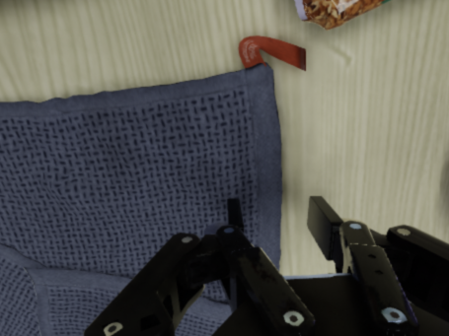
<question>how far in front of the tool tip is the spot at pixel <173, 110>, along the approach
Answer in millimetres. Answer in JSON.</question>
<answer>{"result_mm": 11}</answer>
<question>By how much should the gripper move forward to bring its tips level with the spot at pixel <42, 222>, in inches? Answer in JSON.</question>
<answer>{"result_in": 0.4}</answer>
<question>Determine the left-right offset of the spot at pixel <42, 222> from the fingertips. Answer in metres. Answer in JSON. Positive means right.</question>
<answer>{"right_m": -0.147}</answer>
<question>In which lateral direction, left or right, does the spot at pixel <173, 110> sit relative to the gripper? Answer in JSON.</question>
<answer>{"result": "left"}</answer>
